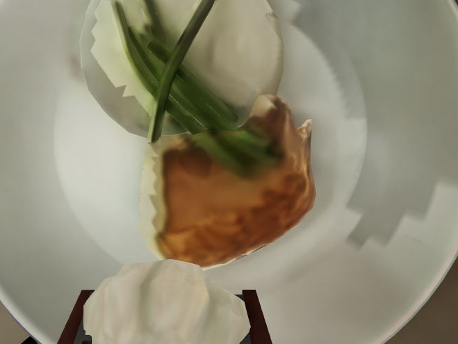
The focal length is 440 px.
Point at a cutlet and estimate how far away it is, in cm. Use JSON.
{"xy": [218, 222], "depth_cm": 19.7}
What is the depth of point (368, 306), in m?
0.189
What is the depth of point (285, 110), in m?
0.196
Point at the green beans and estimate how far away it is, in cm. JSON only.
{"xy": [208, 114], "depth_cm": 20.3}
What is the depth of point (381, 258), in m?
0.197
